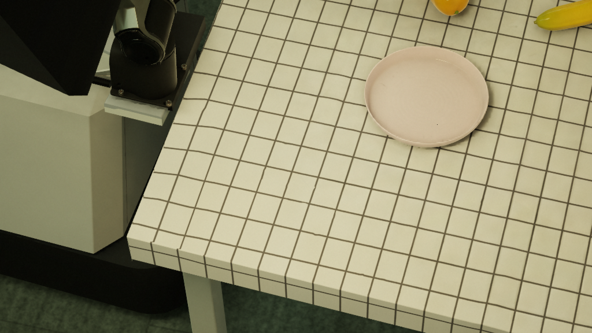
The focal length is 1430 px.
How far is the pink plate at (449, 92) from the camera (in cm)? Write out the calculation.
Actual size ~ 18.5 cm
Edges: (364, 96), (488, 96)
Size in pixels = 488 - 364 = 124 px
Depth = focal length * actual size / size in pixels = 1430 * 18.5 / 124 = 213.3 cm
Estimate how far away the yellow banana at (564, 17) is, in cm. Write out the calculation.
Actual size ~ 3.7 cm
Edges: (561, 5), (567, 28)
Size in pixels = sqrt((567 - 561)**2 + (28 - 5)**2) = 24 px
Depth = focal length * actual size / size in pixels = 1430 * 3.7 / 24 = 220.5 cm
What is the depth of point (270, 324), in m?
2.784
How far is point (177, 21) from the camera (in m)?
2.216
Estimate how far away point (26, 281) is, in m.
2.853
